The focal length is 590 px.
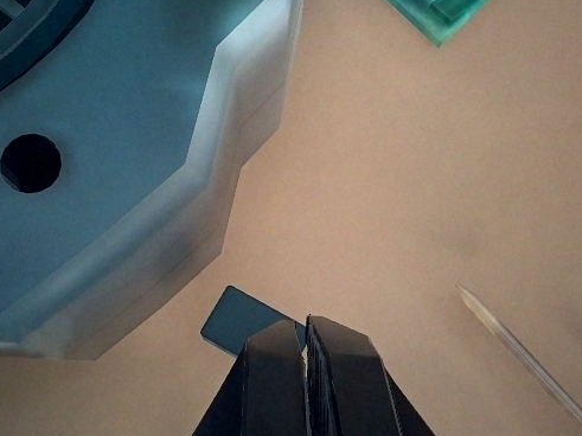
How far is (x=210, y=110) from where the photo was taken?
88 millimetres

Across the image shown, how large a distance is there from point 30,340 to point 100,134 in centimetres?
3.0

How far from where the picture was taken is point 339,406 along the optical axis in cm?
6.7

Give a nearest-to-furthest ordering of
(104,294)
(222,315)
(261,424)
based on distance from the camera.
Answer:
(261,424) < (104,294) < (222,315)

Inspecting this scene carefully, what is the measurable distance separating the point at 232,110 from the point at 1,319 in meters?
0.048

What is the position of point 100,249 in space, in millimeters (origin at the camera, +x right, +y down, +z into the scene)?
(-26, 4, 78)

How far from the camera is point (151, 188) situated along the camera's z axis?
8.2 centimetres

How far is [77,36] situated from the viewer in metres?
0.090

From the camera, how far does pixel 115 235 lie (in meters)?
0.079

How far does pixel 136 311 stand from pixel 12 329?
34 mm

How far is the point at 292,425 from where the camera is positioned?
0.212ft

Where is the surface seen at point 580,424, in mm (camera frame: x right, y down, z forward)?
(55, 40, 115)

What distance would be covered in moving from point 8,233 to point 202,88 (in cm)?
3.4

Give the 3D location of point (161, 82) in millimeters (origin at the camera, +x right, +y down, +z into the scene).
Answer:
(-19, -20, 88)

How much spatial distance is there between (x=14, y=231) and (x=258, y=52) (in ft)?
0.156

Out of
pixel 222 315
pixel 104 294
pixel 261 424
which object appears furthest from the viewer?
pixel 222 315

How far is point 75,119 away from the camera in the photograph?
0.278 feet

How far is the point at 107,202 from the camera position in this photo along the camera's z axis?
0.264 ft

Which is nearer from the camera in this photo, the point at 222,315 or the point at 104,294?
the point at 104,294

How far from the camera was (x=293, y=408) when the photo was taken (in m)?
0.067

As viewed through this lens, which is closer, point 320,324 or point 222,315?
point 320,324

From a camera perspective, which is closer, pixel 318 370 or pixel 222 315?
pixel 318 370
